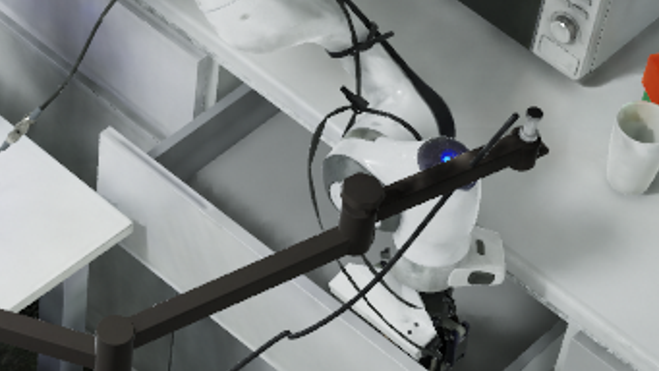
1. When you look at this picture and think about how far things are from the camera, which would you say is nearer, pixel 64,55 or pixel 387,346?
Pixel 387,346.
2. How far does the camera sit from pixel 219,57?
2.95 meters.
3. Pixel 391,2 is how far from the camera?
3.01 meters.
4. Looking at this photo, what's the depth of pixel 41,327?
2.07 meters.
